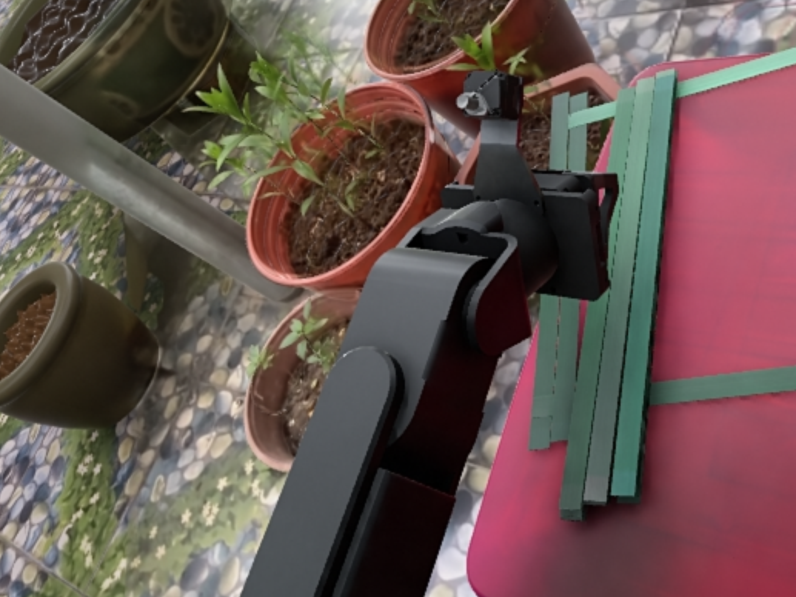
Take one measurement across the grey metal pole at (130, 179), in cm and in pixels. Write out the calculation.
Actual span ≈ 8.9 cm
Opposite edges: (113, 206), (144, 160)
Apparent span = √((144 − 113)² + (206 − 160)²) = 55 px
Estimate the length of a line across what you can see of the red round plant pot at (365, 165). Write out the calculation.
Actual span ≈ 31.3 cm
Opposite edges: (246, 221), (383, 81)
Apparent span = √((383 − 246)² + (221 − 81)²) = 196 px
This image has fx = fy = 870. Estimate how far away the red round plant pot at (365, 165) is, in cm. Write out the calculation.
Distance = focal length × actual span / apparent span = 870 × 31.3 / 196 = 138.9 cm
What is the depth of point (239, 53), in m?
2.224
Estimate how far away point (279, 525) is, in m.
0.393
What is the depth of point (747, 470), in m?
0.508
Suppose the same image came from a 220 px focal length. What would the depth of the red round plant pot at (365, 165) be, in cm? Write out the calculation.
Distance = focal length × actual span / apparent span = 220 × 31.3 / 196 = 35.1 cm
